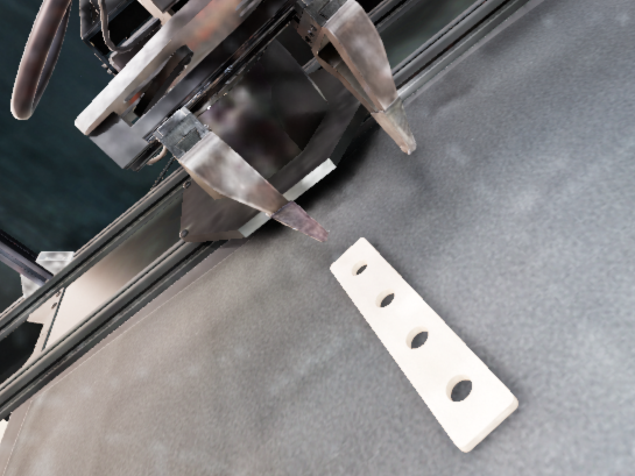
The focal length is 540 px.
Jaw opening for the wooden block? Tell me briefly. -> Around 2.9 cm, I'd say.
